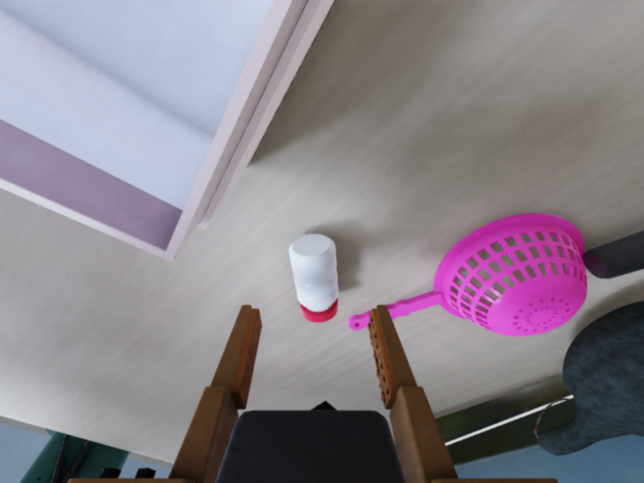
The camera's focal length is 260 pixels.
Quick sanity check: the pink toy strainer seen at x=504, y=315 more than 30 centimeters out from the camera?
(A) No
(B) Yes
(A) No
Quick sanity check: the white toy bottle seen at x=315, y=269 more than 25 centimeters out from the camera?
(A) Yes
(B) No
(B) No
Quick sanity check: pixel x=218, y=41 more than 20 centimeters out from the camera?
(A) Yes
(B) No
(B) No
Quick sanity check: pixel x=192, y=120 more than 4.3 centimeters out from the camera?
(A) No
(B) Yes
(B) Yes
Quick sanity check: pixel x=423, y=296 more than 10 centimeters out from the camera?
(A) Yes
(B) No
(A) Yes
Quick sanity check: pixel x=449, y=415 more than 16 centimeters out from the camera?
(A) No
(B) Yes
(B) Yes
